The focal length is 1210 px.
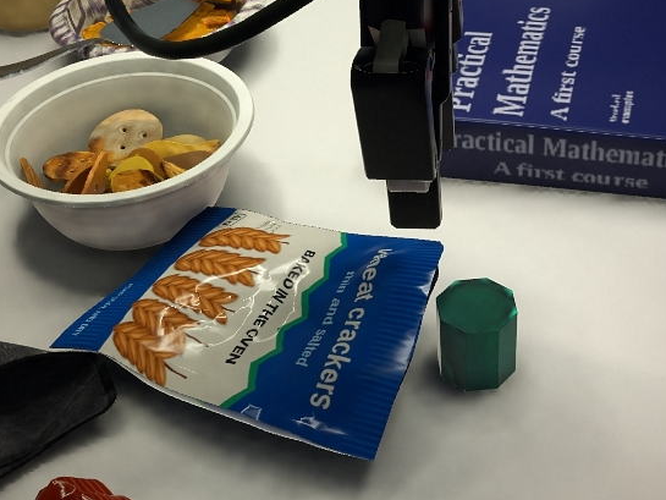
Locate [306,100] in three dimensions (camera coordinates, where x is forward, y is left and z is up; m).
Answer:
(0.812, 0.018, 0.099)

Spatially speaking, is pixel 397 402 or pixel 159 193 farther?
pixel 159 193

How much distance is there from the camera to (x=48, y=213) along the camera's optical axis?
679 millimetres

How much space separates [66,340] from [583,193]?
30.8 cm

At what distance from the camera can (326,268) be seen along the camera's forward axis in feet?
2.053

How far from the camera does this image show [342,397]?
21.93 inches

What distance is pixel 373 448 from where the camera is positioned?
54.3cm

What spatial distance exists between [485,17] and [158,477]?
0.381 metres

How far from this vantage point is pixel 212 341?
23.73 inches

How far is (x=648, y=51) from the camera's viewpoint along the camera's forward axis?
2.419ft

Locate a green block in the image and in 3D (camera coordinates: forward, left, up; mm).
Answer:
(485,356), at (580, -73, -51)

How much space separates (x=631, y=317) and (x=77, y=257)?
0.312 meters

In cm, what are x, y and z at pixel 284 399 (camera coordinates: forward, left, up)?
(56.7, 2.3, -7.0)

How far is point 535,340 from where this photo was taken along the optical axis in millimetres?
619

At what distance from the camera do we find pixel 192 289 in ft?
2.047

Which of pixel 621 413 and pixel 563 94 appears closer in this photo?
pixel 621 413

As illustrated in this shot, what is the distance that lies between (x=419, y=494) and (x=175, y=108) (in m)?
0.320

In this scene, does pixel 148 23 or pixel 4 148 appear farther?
pixel 148 23
